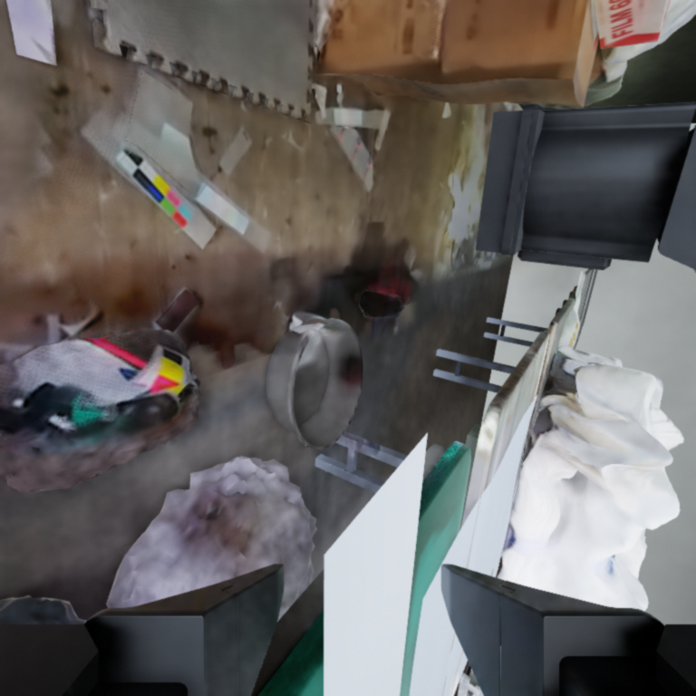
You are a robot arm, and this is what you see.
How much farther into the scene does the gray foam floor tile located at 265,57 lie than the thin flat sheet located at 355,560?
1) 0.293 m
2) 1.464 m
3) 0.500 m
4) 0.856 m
4

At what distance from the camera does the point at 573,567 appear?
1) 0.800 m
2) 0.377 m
1

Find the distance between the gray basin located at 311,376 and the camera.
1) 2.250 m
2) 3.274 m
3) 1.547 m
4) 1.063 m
3

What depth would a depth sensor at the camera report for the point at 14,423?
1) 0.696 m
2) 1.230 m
1

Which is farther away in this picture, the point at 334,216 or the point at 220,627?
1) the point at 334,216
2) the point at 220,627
1

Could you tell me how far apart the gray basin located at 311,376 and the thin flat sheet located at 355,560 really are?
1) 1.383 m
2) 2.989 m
1

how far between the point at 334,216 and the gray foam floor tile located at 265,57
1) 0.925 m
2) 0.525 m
2

